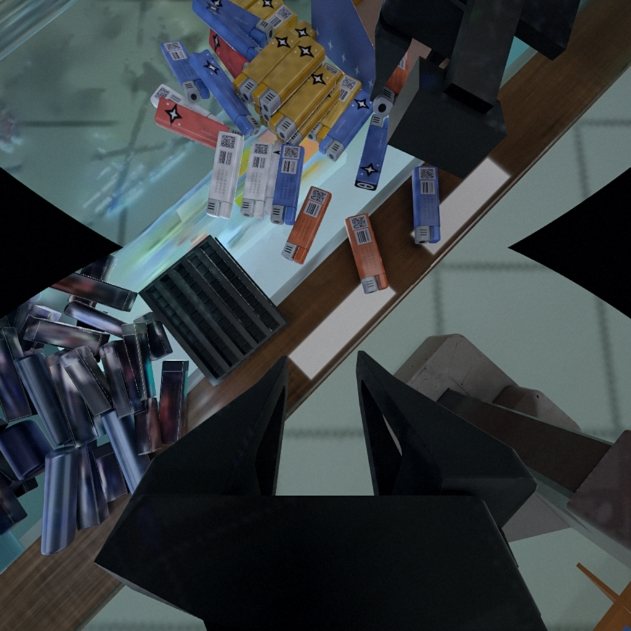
Is the blue lighter seen at x=426, y=199 or point x=578, y=462 the nearer one? Answer in a sentence.
Of the blue lighter seen at x=426, y=199 and point x=578, y=462, the camera is closer to the blue lighter seen at x=426, y=199.
Give an estimate of the distance between point x=232, y=67 and the black slotted tray seen at x=244, y=319. Answer in a sentence.
The real-world distance between point x=232, y=67 and the black slotted tray seen at x=244, y=319 is approximately 28.3cm.
Which object, point x=422, y=407 or the black slotted tray seen at x=244, y=319, has more distance to the camera? Answer in a sentence.
Between point x=422, y=407 and the black slotted tray seen at x=244, y=319, the object deeper in the scene is the black slotted tray seen at x=244, y=319.
In terms of distance to the camera, which is greater: point x=232, y=67 or the dark rectangular block seen at x=123, y=396? Answer in a sentence.
Of point x=232, y=67 and the dark rectangular block seen at x=123, y=396, the camera is farther from point x=232, y=67.
What depth would a depth sensor at the camera report for point x=166, y=373? Tell me briefly.
The range from the camera to point x=166, y=373 is 24.3cm.
Less than 11cm from the camera: is that where point x=43, y=453 is? (Y/N)
N.
What depth would a depth sensor at the camera report for point x=355, y=11? Answer in a sentence.
From where the picture was taken, point x=355, y=11 is about 23.5cm away.
What's the depth to point x=274, y=215? Tell me briefly.
The scene depth at point x=274, y=215 is 24.7cm.
